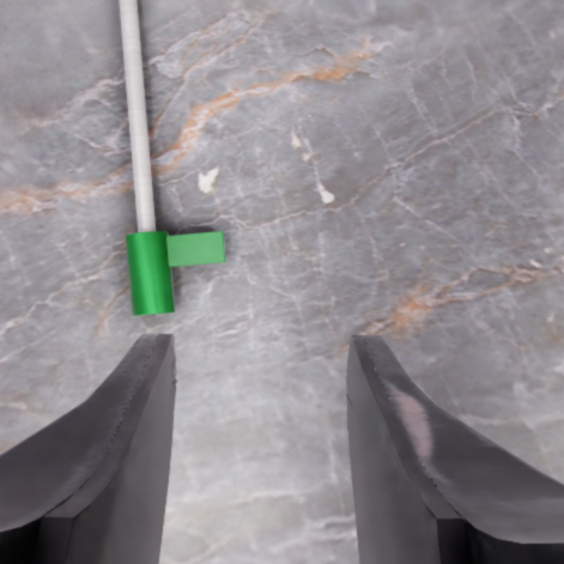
**Question:** How far is the spot at (405, 362) from the rod at (155, 262) in inches?
**Answer:** 4.2 inches

**Question:** If I'm looking through this camera, how far away is the rod at (155, 262) in inches?
**Answer:** 12.2 inches

**Question:** Depth estimate for the spot at (189, 287), please. Report lengths in inches.
**Answer:** 12.8 inches

**Question:** Using depth, how far is the spot at (205, 305) from the spot at (58, 223) in inches?
**Answer:** 2.7 inches

**Question:** What's the z-distance of the spot at (205, 305) from the camera in inches?
**Answer:** 12.8 inches

**Question:** Estimate how far from the lens the spot at (285, 448) is. Report lengths in inches.
**Answer:** 12.8 inches

